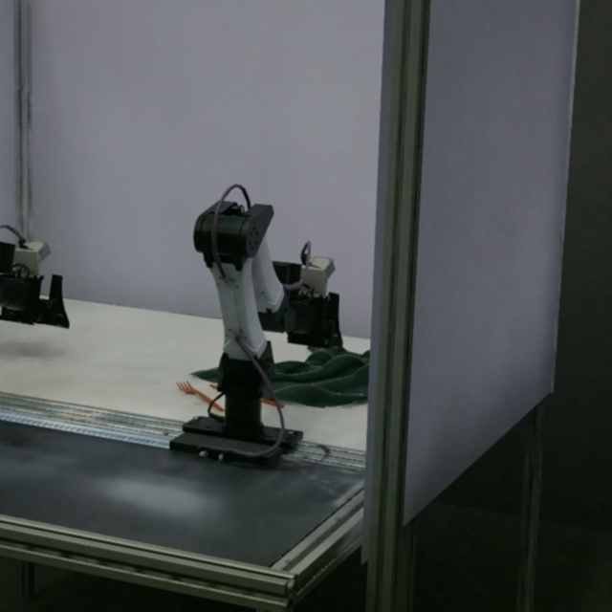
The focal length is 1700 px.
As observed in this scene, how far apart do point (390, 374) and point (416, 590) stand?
186.4cm

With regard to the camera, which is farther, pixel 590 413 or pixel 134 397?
pixel 590 413

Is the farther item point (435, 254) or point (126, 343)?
point (126, 343)

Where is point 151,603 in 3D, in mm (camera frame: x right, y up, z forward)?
(-370, -714, 4084)

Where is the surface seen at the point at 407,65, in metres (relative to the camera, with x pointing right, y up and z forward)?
(0.141, 0.332, 2.353)

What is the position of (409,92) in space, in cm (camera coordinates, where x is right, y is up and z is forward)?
(14.3, 29.4, 234.7)

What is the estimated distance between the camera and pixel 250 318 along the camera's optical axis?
277.9cm

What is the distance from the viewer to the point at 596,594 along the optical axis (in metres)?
4.229

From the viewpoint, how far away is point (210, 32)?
3.613m

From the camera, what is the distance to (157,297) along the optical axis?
379.4 cm

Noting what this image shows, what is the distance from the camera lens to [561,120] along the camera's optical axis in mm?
3301

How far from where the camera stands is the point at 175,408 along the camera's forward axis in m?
3.037

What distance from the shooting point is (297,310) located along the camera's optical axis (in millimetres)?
2983

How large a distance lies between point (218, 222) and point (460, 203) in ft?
1.307

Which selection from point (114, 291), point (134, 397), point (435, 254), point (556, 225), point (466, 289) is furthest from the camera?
point (114, 291)

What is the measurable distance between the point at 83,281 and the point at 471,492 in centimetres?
147.0

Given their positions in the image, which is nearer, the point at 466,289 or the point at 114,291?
the point at 466,289

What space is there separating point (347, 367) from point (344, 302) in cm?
38.3

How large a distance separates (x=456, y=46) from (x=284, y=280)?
1.761 feet

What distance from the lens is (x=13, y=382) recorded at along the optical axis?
3.165 meters

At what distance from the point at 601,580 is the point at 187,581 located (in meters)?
2.178

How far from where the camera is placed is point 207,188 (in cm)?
369.0

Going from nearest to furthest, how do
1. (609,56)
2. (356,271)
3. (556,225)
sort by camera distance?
(556,225)
(356,271)
(609,56)
